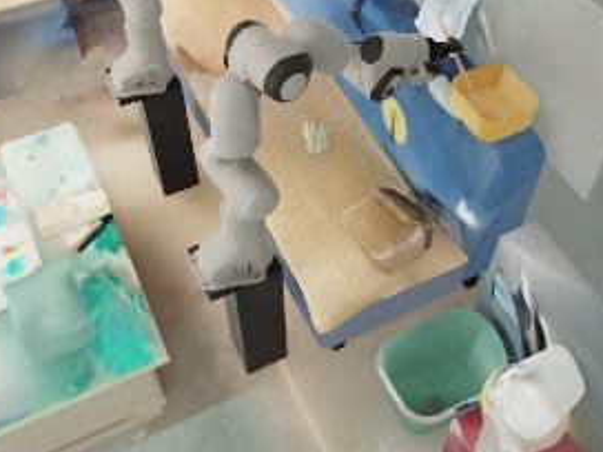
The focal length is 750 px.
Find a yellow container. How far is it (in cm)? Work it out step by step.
Position in the image: (513, 98)
Edges: (467, 70), (518, 131)
Size in pixels = √((518 − 467)² + (131 − 70)²) = 80 px
Actual size ≈ 22.1 cm
Depth = focal length × actual size / size in pixels = 750 × 22.1 / 80 = 207.2 cm
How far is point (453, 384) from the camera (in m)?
2.368
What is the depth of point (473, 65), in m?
2.202
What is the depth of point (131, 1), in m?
2.165
